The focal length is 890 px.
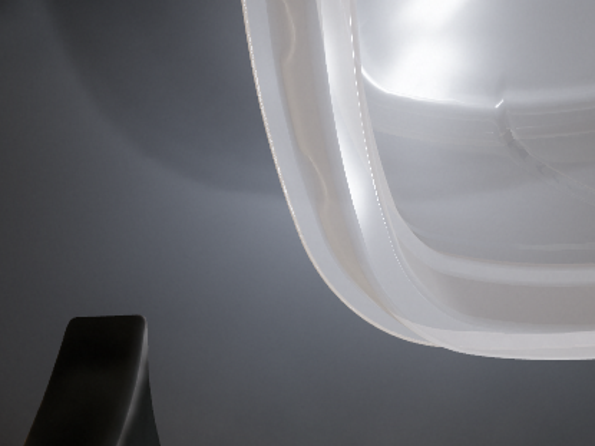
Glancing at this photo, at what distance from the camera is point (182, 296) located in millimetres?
191

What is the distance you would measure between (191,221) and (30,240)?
1.26 inches

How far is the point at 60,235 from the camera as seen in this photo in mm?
175

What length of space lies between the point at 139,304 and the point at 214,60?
5.4 centimetres

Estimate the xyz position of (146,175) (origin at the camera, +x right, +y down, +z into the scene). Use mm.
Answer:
(-30, -9, 176)

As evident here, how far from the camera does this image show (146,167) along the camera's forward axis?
0.575ft

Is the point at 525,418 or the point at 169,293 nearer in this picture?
the point at 169,293

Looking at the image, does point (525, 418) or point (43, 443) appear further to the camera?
point (525, 418)

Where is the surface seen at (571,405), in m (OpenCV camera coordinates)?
(0.078, 0.052, 0.250)

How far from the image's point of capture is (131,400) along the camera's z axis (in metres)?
0.076

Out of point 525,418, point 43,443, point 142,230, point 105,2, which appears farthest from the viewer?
point 525,418

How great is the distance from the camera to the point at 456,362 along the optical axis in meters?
0.227

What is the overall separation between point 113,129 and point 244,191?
30 millimetres

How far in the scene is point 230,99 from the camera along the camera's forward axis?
0.574ft

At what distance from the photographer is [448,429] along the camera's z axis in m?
0.237

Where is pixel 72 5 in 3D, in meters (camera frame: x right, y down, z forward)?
(-0.040, -0.038, 0.157)

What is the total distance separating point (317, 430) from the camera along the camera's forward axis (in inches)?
8.70

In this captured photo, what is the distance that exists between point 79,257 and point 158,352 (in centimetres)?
3.0

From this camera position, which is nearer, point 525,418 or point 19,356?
point 19,356

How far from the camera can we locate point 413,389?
22.6 cm

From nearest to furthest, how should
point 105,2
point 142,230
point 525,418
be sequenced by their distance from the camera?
point 105,2 → point 142,230 → point 525,418

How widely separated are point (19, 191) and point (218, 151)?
0.039 m
